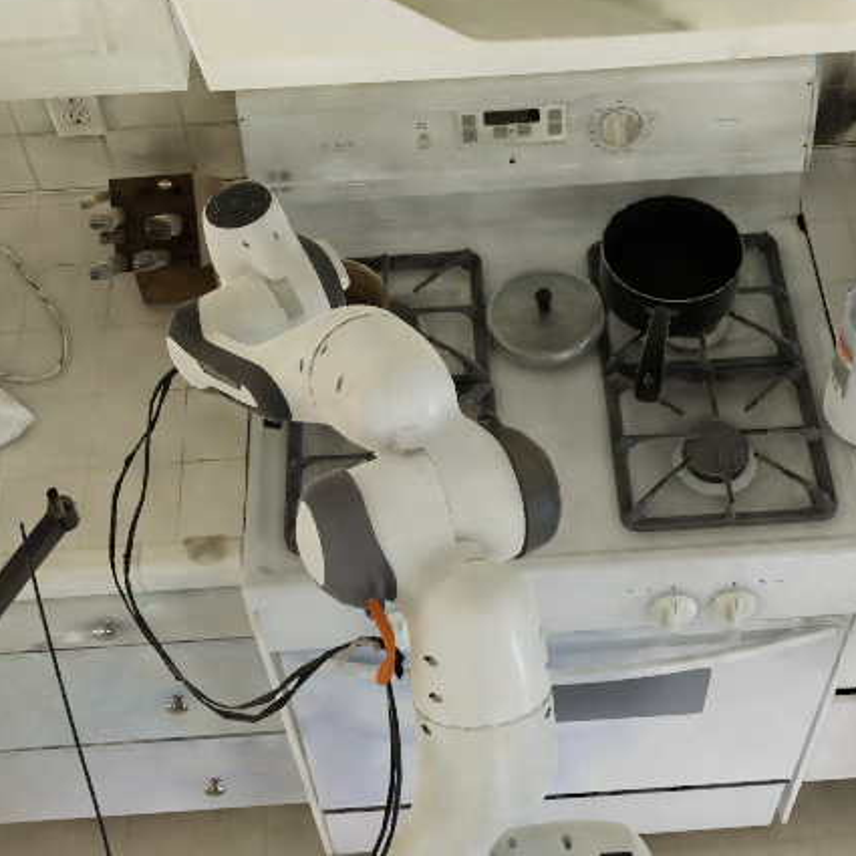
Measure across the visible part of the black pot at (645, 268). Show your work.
Actual size ≈ 16.6 cm
Edge pixels: (604, 299), (734, 299)
Size in the image = 734 − 604 = 130 px
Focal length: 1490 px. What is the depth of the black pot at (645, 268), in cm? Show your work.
Distance from the camera = focal length × actual size ÷ size in the image = 1490 × 16.6 ÷ 130 = 190.3 cm
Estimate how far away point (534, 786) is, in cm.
115.7
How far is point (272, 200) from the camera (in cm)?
149.9
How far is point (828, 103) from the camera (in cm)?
209.2
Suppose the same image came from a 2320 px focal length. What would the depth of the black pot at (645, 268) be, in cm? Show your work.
Distance from the camera = focal length × actual size ÷ size in the image = 2320 × 16.6 ÷ 130 = 296.2 cm
